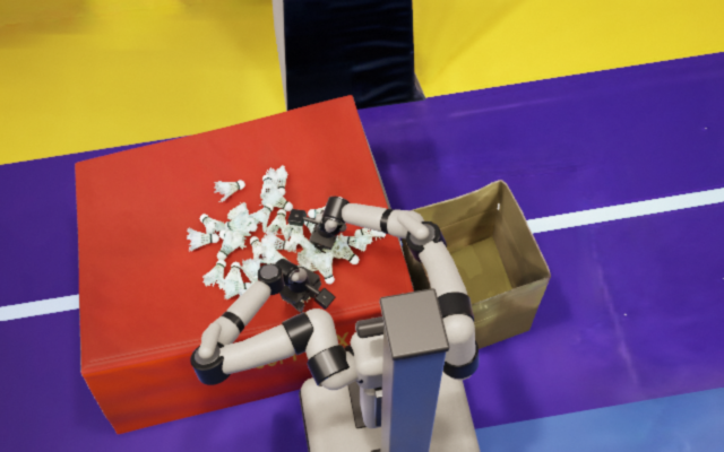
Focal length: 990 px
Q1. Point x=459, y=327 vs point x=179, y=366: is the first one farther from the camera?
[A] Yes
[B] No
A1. B

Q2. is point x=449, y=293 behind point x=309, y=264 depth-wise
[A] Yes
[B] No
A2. B

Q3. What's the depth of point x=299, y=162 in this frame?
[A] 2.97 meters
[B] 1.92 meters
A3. A

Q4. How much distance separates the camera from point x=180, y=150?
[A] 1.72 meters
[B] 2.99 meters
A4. B

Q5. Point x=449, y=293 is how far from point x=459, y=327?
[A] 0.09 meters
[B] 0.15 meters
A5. A

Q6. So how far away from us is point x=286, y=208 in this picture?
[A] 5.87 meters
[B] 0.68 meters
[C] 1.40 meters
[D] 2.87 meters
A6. D

